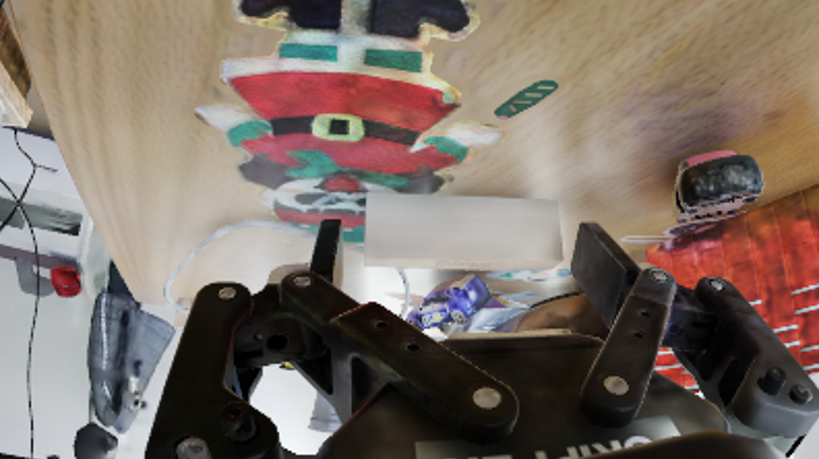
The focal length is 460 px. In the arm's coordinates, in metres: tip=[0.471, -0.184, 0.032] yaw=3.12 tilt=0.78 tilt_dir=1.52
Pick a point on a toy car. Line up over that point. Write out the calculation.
Toy car: at (449, 298)
Where the gripper would land: (456, 197)
Offset right in the image ≈ 0.015 m
Offset up in the image ≈ -0.115 m
Image right, in the arm's axes = (cos(yaw), sin(yaw)) = (cos(3.12), sin(3.12)) = (-1.000, 0.022)
Image up, in the arm's axes = (-sin(yaw), cos(yaw)) = (-0.022, -1.000)
Move = offset right × image right + offset up × image up = 0.015 × (-1.000, 0.022) + (-0.115) × (-0.022, -1.000) = (-0.012, 0.115) m
Goal = tip + move = (0.471, -0.184) + (-0.012, 0.115) = (0.459, -0.069) m
Distance to move = √((-0.012)² + 0.115²) = 0.116 m
Lined up already (within 0.02 m)? 0.116 ≥ 0.02, so no
